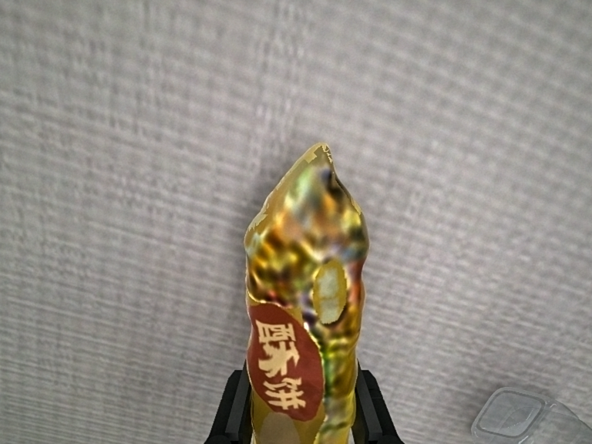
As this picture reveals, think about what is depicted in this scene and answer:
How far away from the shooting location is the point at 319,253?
0.077m

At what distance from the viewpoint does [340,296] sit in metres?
0.081

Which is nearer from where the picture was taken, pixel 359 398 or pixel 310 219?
pixel 310 219

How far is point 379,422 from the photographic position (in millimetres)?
94

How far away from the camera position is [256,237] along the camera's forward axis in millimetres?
79

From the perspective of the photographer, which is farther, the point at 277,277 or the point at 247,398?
the point at 247,398

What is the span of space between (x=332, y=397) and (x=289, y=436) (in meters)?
0.028

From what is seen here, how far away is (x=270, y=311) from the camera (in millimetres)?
83

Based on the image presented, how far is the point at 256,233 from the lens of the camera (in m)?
0.078

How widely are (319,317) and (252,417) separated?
0.060 metres

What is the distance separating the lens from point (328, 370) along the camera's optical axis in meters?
0.089

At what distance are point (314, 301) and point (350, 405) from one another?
5.2 cm

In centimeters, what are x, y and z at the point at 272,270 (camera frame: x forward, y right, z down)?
(7.9, -0.8, 1.7)

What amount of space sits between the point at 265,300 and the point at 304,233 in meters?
0.029

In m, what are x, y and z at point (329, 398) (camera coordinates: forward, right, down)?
(0.092, 0.014, 0.072)

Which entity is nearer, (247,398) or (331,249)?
(331,249)

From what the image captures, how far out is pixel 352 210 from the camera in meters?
0.077

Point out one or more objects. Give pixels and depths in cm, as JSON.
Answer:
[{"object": "golden snack bag", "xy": [288, 277], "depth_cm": 7.9}]
